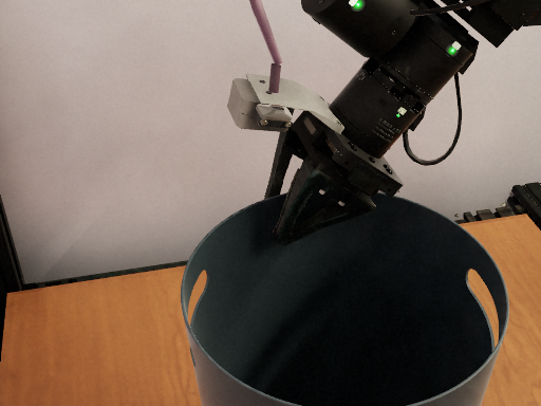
Find the distance between the spot at [36, 360] and the camera. Measure in centimeters. Format: JSON -> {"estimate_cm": 83.9}
What's the camera's distance to the spot at [108, 111], in centimeters? Format: JSON -> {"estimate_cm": 89.1}
What distance separates the spot at [53, 317] from the camera, in centimeters? Format: JSON -> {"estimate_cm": 89.3}
how far is it the spot at [53, 317] to the spot at [518, 201]
Measure in centimeters. Format: JSON -> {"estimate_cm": 67.8}
how far away is the spot at [518, 201] from the camera in this shot
Measure in centimeters. Format: JSON -> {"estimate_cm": 109.5}
What's the depth of the spot at [63, 24] in this frame, in centimeters? Format: JSON -> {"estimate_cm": 81.9}
How far away does the spot at [492, 397] sit from the point where this was shot, in centimeters? Format: JSON -> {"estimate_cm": 78.5}
